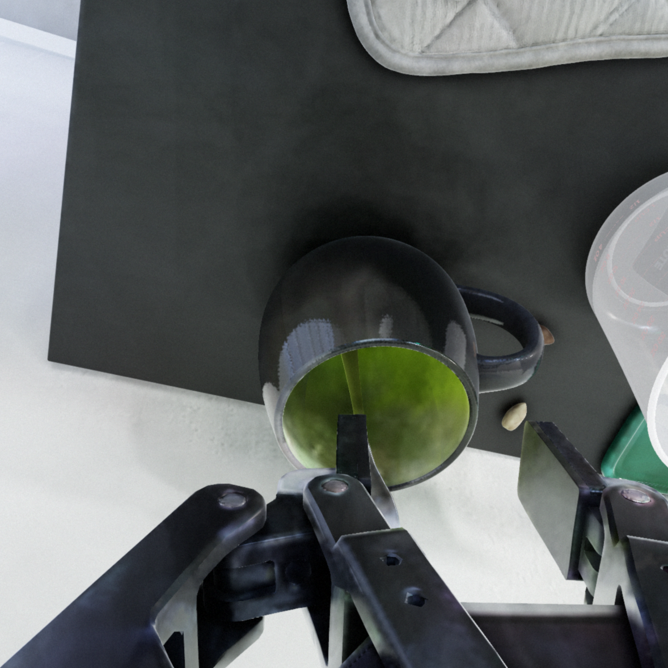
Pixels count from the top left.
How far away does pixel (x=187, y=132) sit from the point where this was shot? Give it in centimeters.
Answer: 31.5cm
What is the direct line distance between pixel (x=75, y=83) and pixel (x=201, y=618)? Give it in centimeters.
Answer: 26.3cm
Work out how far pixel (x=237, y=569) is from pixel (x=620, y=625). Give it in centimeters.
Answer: 6.2cm
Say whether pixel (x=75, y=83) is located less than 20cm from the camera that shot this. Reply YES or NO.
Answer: NO
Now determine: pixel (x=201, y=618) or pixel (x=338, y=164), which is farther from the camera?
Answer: Pixel (x=338, y=164)
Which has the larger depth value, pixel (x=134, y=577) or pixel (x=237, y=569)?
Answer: Pixel (x=237, y=569)
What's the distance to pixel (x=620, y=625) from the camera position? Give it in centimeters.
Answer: 9.0cm
